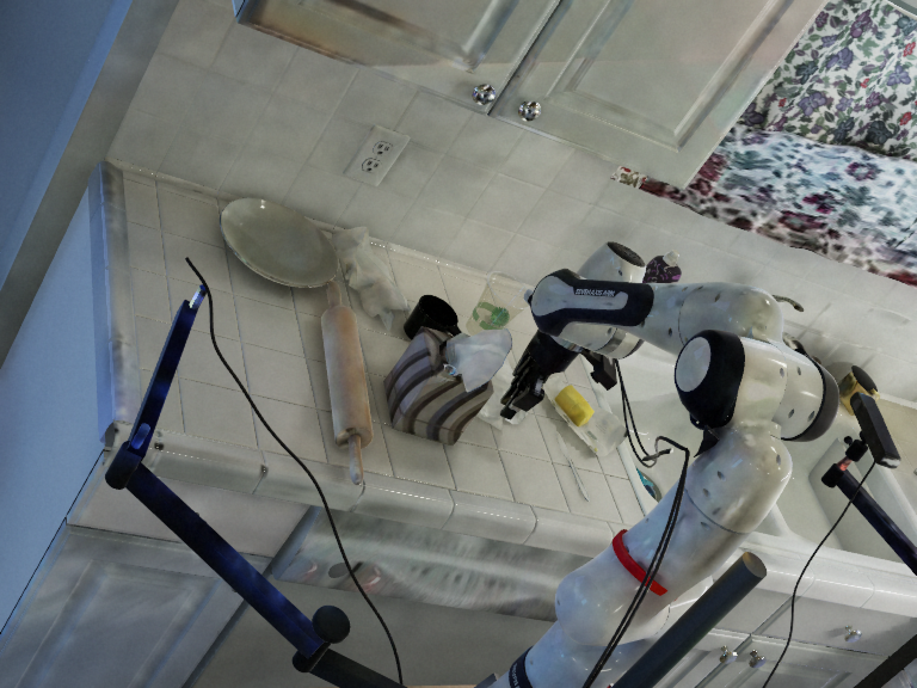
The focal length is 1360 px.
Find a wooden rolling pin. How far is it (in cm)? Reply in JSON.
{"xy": [348, 411], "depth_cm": 202.8}
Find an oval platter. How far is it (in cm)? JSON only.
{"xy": [268, 250], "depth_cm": 229.5}
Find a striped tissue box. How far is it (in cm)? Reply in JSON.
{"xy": [429, 382], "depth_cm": 208.0}
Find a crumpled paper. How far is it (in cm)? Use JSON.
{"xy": [377, 295], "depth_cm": 234.7}
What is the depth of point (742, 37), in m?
1.973
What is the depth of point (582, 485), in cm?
229.1
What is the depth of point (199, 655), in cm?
222.1
